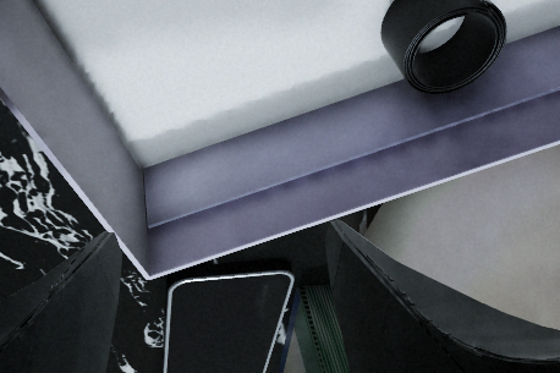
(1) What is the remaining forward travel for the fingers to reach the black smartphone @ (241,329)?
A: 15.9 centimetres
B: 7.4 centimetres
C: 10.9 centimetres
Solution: B
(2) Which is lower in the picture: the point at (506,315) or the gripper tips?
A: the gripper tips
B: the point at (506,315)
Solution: B
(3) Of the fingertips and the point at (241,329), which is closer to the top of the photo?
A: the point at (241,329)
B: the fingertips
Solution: B
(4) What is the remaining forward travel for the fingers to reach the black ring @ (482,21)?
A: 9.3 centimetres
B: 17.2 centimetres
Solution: A
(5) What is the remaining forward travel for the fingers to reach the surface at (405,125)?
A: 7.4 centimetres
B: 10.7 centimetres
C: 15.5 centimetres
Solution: A
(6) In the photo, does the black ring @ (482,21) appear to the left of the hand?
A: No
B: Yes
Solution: A
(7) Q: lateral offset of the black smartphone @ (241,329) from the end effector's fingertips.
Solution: right by 0.6 centimetres
